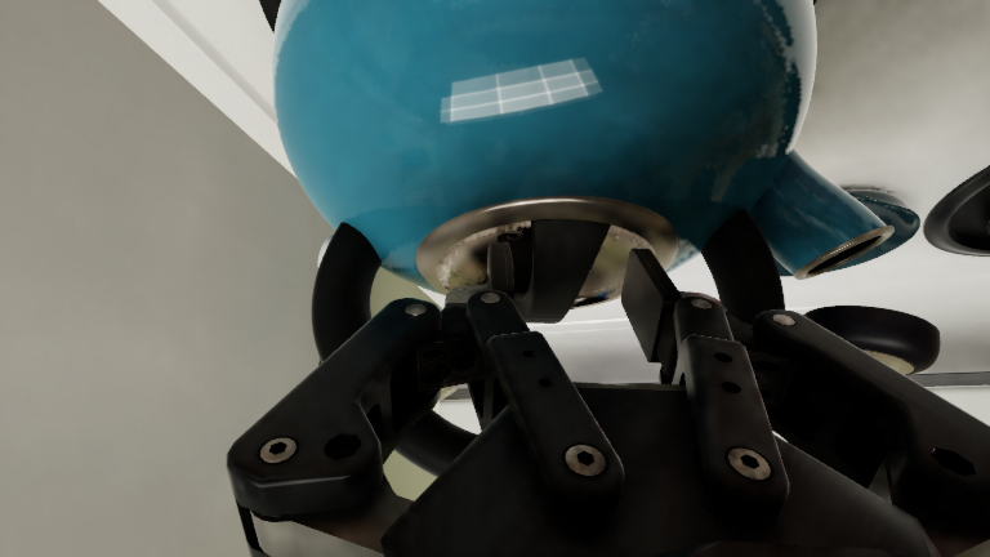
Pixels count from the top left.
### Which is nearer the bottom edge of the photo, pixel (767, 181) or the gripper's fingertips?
the gripper's fingertips

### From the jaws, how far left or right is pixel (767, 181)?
right: 70 millimeters

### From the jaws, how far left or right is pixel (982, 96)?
right: 245 millimeters

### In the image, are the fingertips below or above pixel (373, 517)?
above

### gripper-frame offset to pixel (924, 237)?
right: 348 millimeters / down: 88 millimeters / forward: 237 millimeters

